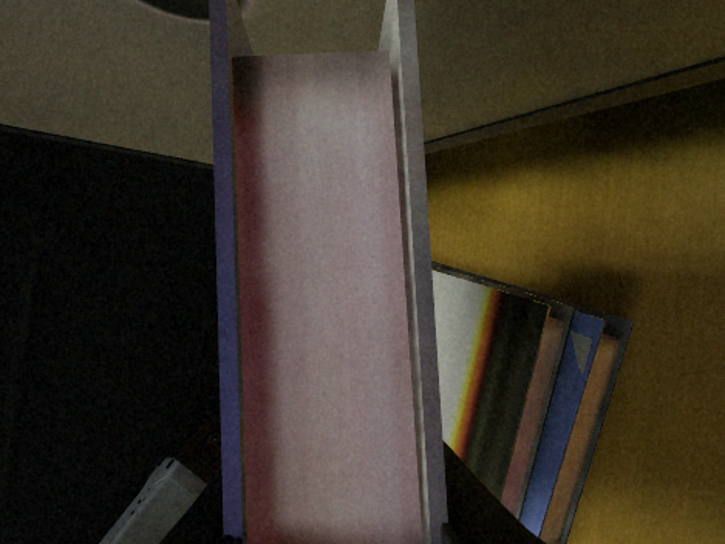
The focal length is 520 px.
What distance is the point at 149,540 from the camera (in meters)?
0.53

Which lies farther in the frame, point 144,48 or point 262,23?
point 144,48

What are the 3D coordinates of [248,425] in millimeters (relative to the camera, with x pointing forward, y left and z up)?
(67, 15, -20)

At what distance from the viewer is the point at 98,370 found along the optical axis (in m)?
1.11

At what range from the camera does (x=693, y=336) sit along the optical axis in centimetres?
30.8

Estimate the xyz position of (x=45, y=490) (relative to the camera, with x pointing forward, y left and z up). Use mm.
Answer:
(1090, 670, -462)

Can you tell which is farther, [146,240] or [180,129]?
[146,240]

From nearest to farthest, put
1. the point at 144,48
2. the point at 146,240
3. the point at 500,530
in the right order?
the point at 500,530 → the point at 144,48 → the point at 146,240

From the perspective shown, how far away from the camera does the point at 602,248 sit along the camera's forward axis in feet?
1.18

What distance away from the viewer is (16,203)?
3.235 ft

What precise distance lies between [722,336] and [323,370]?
308 millimetres

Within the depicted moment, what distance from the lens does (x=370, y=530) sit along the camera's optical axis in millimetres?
66

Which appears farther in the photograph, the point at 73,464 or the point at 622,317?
the point at 73,464

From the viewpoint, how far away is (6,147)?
97.2 centimetres

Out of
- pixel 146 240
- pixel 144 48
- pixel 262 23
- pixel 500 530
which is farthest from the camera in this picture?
pixel 146 240

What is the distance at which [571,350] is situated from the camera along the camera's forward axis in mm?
336

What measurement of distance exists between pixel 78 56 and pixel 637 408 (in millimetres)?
362

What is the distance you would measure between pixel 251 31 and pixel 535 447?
0.983 ft

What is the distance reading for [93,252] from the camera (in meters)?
1.09

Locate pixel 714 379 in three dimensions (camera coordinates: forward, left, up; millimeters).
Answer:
(298, -197, -60)

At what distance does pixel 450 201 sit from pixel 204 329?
86.1 cm

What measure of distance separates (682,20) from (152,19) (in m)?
0.18

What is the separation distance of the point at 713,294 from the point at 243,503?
32.0 cm
